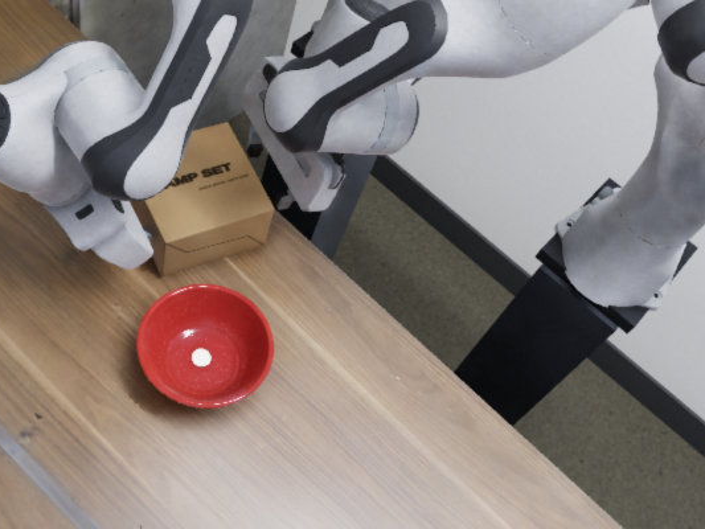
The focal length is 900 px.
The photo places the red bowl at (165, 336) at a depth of 111.0 centimeters.
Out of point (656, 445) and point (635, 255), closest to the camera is point (635, 255).
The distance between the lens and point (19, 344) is 106.9 centimeters.
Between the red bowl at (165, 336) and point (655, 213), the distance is 63.4 centimeters.
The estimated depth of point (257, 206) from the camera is 115.0 centimeters.
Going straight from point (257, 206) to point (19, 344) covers 33.6 centimeters.
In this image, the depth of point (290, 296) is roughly 119.5 centimeters.
